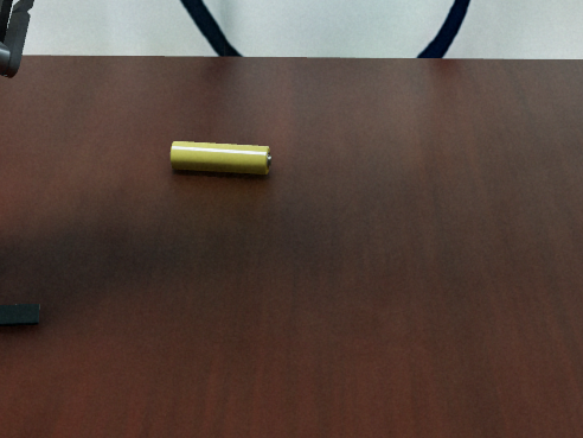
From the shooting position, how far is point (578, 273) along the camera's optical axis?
0.599 metres

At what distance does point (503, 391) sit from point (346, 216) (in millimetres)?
156

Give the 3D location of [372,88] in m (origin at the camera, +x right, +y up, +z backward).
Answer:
(0.047, 0.076, -0.802)

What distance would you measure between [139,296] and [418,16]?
34.9 cm

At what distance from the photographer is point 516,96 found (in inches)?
31.17

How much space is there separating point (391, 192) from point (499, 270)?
89mm

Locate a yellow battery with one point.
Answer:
(242, 156)

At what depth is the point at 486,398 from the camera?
1.673ft

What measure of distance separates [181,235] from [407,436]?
0.179 metres

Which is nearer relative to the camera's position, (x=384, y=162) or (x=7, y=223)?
(x=7, y=223)

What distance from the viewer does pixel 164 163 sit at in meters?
0.701

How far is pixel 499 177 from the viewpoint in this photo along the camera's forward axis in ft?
2.261

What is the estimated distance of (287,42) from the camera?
0.862 m

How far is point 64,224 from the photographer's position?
63.5cm

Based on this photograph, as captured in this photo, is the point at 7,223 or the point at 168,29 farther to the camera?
the point at 168,29

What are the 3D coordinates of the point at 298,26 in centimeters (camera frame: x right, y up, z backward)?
(0.4, 11.9, -85.7)

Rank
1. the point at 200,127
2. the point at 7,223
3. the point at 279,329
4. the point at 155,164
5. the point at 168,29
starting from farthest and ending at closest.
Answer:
the point at 168,29
the point at 200,127
the point at 155,164
the point at 7,223
the point at 279,329

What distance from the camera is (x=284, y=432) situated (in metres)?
0.488
